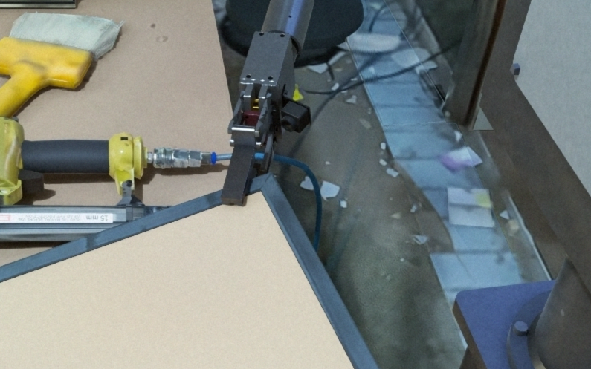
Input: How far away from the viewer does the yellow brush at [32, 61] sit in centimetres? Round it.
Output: 117 centimetres from the camera.
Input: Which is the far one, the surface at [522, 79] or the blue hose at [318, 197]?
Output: The blue hose at [318, 197], I'd say.
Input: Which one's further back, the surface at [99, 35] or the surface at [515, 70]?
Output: The surface at [99, 35] is deeper.
